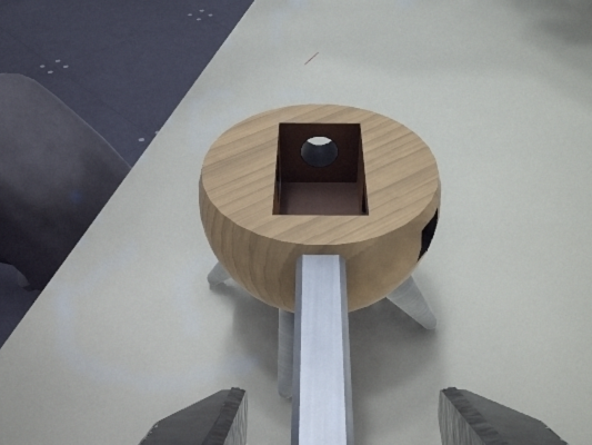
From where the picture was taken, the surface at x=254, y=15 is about 11.8 inches away.
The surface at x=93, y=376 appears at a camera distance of 6.0 inches.
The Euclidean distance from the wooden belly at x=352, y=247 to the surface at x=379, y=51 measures 6.7 inches.
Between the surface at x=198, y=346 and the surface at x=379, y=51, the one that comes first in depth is the surface at x=198, y=346.
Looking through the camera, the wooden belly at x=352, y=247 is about 4.8 inches away.
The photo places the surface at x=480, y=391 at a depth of 5.8 inches.
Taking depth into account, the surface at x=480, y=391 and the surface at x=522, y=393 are 0.4 inches apart.
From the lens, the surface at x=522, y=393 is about 5.8 inches away.
